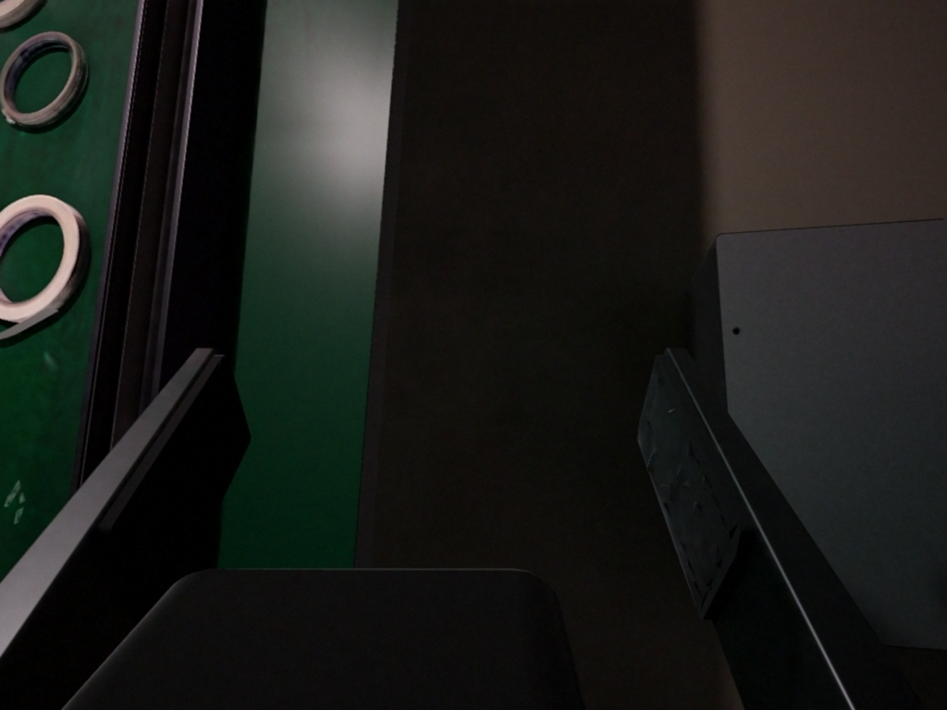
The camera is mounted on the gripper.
[request] Give the horizontal offset in the image from the fingertips to pixel (x=156, y=358).
[reply] left by 19.1 cm
[request] What is the projected distance from the fingertips to pixel (x=156, y=358) along the approach direction?
[reply] 18.8 cm
[request] Pixel (x=210, y=255), left of the hand or right of it?
[reply] left
[request] Current distance from fingertips to pixel (x=200, y=5)?
[reply] 42.0 cm
